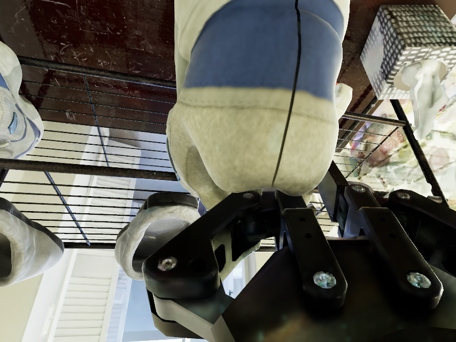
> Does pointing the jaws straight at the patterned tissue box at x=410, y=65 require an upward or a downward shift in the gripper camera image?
up
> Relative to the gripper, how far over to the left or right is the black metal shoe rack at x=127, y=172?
left by 0.189 m
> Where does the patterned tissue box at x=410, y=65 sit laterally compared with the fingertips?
right by 0.231 m
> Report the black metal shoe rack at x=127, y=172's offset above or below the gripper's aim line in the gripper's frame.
down by 0.077 m
